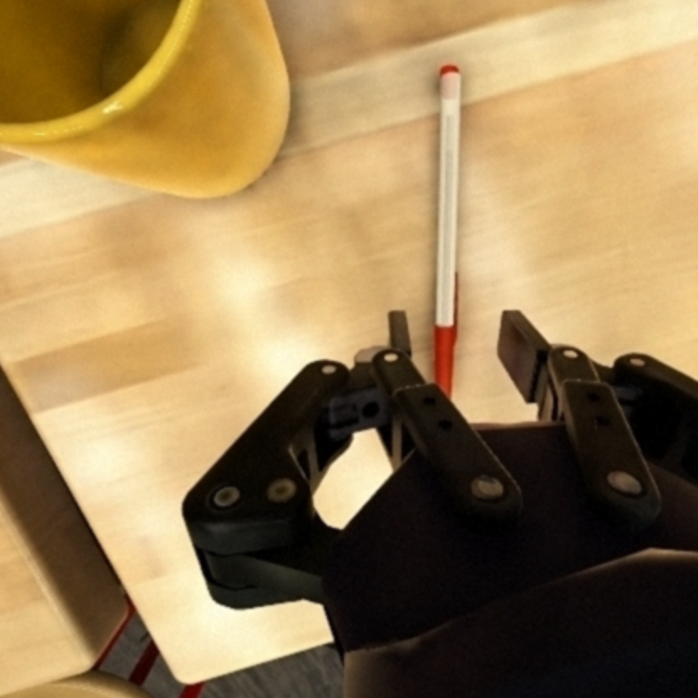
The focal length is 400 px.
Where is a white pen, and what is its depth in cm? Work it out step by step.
Location: (451, 91)
Opposite edges: (445, 326), (450, 65)
Span in pixels = sqrt((450 - 445)^2 + (326 - 65)^2) = 261 px
Actual span: about 10.8 cm
Depth = focal length * actual span / span in pixels = 400 * 10.8 / 261 = 16.6 cm
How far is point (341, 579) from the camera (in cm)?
6.4
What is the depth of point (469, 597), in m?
0.060
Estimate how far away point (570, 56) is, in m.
0.175
